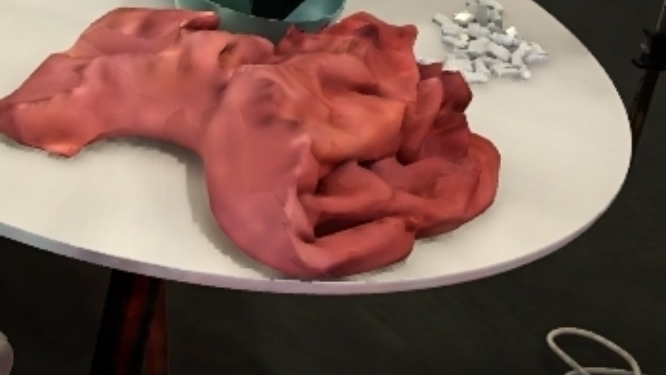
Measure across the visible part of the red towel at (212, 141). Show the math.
Actual size ≈ 46.4 cm
Opposite edges: (9, 137), (496, 147)
Size in pixels = sqrt((496 - 9)^2 + (147 - 137)^2) = 487 px
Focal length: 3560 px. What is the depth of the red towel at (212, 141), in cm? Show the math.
Depth = focal length * actual size / size in pixels = 3560 * 46.4 / 487 = 339.2 cm
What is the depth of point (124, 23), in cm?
332.4
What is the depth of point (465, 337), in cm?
461.9
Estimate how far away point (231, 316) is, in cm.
455.7
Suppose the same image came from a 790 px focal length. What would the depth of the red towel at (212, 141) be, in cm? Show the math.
Depth = focal length * actual size / size in pixels = 790 * 46.4 / 487 = 75.3 cm
